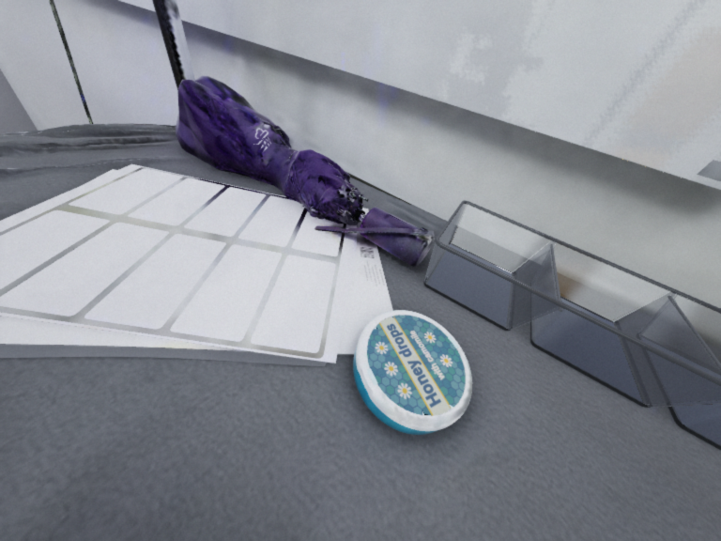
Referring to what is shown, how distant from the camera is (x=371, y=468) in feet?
0.414

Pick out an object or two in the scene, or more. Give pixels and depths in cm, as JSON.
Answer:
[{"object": "white label sheets", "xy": [261, 278], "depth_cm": 20.0}, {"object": "clear divided tray", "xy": [605, 321], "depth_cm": 25.9}, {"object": "purple umbrella", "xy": [258, 146], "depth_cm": 30.9}]

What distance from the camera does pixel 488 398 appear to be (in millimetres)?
168

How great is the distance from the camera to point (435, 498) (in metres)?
0.122

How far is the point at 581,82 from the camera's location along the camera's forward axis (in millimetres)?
217

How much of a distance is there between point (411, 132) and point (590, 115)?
188mm

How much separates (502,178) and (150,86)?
838mm

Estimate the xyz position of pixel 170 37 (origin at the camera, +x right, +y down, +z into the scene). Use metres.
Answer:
(-0.265, -0.325, 0.329)

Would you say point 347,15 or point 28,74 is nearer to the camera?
point 347,15

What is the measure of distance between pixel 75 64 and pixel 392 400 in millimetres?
1302

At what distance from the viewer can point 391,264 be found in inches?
10.13

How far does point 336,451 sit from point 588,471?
0.521 feet

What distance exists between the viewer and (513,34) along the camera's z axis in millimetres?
224

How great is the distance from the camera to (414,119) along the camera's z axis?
1.059 feet

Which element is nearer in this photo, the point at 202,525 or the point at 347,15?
the point at 202,525

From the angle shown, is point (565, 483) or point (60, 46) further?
point (60, 46)

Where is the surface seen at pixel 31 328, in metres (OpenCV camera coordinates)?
(-0.192, 0.034, 0.138)

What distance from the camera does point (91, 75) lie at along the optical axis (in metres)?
0.717
